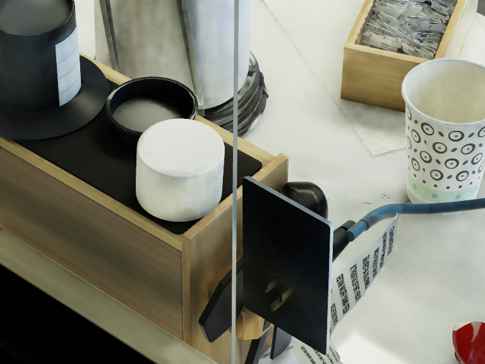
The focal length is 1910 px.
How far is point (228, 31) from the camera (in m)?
1.637
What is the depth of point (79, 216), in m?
1.405
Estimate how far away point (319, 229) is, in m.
1.177
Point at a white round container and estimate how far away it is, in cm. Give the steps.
Position in the image: (195, 169)
Opposite edges: (178, 221), (181, 118)
Apparent size = sqrt((181 - 178)^2 + (221 - 118)^2) = 103 px
True size: about 7.5 cm
Distance = focal length * true size / apparent size = 1910 * 7.5 / 103 = 139.1 cm
